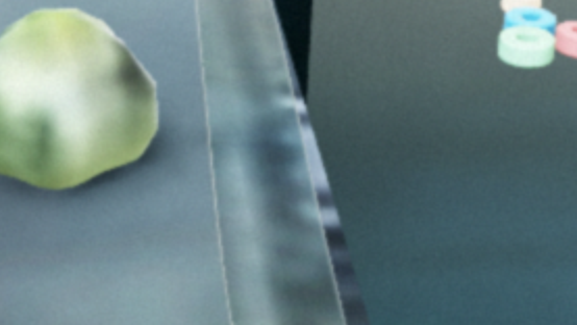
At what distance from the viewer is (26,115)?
1.178ft

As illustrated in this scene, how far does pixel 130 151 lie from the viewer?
0.378 m

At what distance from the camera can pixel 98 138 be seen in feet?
1.203

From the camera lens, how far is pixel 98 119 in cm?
36.5

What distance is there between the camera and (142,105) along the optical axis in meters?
0.373

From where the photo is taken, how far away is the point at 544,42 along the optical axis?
944 mm

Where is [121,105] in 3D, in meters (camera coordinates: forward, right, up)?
(0.369, -0.044, 0.015)

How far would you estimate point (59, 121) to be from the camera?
0.357 metres

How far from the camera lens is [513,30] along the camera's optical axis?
3.154 ft

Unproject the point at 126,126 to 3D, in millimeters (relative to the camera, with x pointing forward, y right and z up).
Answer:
(372, -44, 10)
